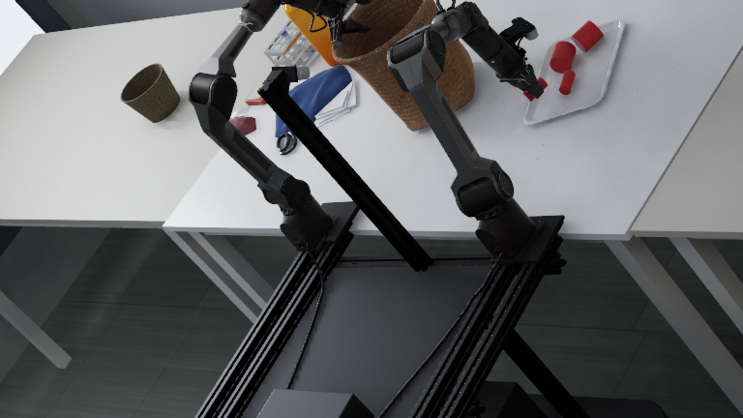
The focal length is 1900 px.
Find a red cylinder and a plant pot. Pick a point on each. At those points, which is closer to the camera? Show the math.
Red cylinder: at (589, 37), depth ≈ 387.8 cm
Plant pot: at (149, 99), depth ≈ 489.4 cm
Comparison: 387.8 < 489.4
Closer: red cylinder
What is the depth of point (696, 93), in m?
3.577
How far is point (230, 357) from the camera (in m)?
5.433
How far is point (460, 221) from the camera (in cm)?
376.5
